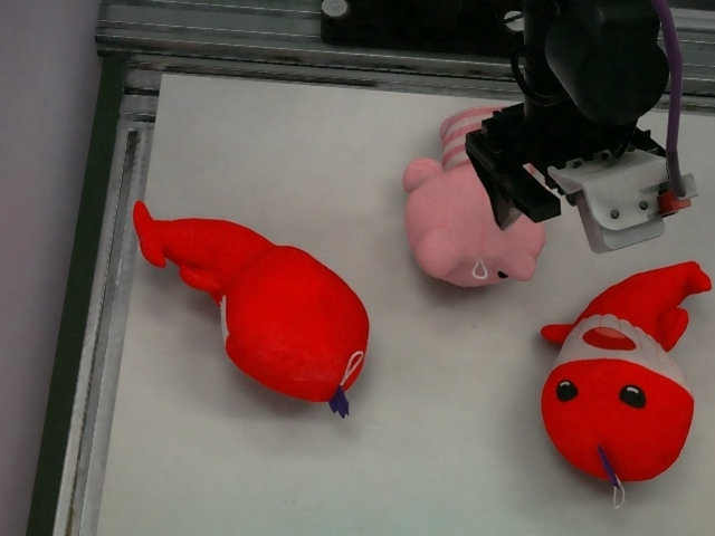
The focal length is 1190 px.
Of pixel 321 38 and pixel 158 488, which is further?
pixel 321 38

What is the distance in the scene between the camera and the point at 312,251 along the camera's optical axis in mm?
1020

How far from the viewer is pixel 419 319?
99.6 centimetres

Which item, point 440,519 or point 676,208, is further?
point 440,519

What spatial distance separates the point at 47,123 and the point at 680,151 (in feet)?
1.87

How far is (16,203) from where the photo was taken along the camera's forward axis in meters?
0.84

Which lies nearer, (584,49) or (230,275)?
(584,49)

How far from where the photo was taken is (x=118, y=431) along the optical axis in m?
0.93

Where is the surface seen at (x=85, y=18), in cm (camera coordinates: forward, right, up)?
(107.1, -24.4, 22.4)

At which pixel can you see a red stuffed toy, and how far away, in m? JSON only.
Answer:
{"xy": [628, 395], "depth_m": 0.867}

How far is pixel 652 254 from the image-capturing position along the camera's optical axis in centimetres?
104.6

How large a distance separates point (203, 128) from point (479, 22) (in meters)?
0.29

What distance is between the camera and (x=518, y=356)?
98.6cm

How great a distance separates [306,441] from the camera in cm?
93.4

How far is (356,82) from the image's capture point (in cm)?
114.0

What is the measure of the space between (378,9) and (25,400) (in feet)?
1.65

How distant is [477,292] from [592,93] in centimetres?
36.0

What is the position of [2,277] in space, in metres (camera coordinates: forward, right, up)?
(0.818, -0.243, -0.007)
